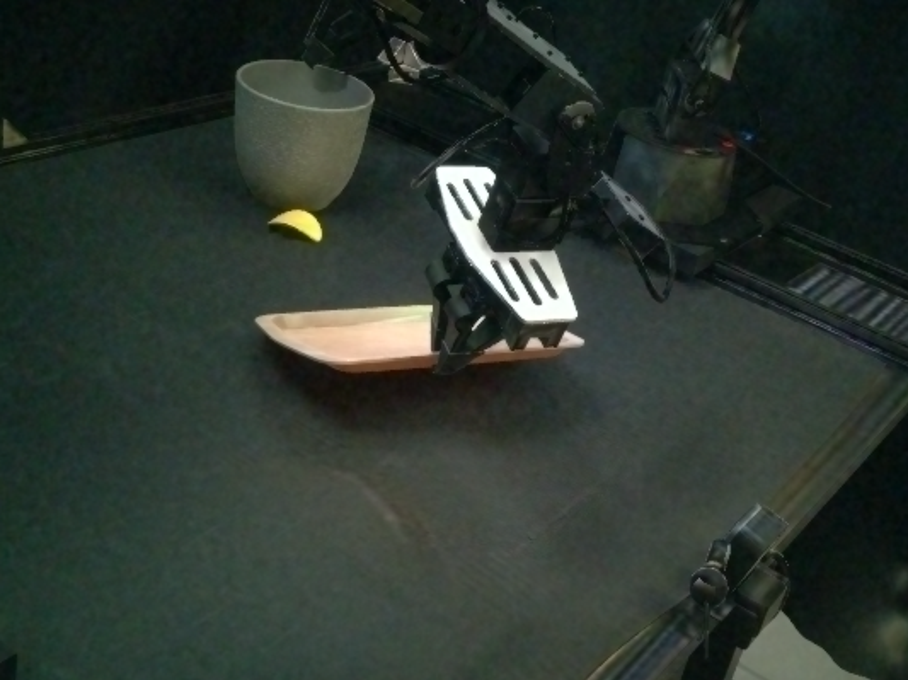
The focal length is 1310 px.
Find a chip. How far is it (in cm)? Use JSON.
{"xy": [309, 224], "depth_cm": 117.4}
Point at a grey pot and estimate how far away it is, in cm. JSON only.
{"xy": [319, 144], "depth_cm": 115.6}
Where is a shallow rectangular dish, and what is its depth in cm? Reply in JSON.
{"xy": [363, 351], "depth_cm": 94.7}
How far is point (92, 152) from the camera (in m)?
1.23
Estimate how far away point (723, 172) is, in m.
1.28
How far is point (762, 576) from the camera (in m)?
0.86
